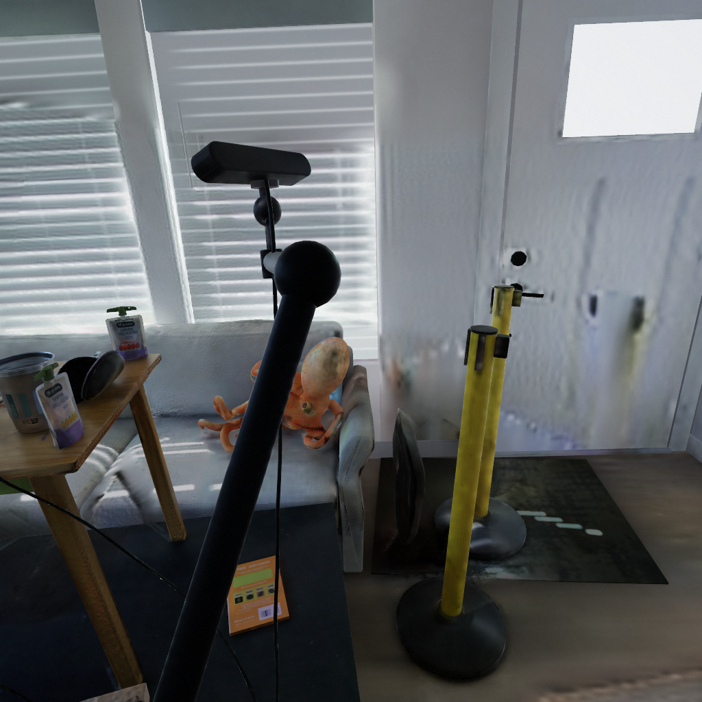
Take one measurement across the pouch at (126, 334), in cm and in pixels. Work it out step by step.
Real span ≈ 11.3 cm
Edges: (122, 315), (133, 361)
Span in pixels = sqrt((133 - 122)^2 + (361 - 315)^2) = 47 px
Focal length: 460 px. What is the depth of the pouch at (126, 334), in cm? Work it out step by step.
Distance = focal length * real span / span in pixels = 460 * 11.3 / 47 = 110.6 cm
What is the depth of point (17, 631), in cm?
103.5
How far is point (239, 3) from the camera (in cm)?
172.5
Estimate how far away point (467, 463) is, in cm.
122.8
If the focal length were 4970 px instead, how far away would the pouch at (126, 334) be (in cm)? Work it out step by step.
Distance = focal length * real span / span in pixels = 4970 * 11.3 / 47 = 1194.9 cm
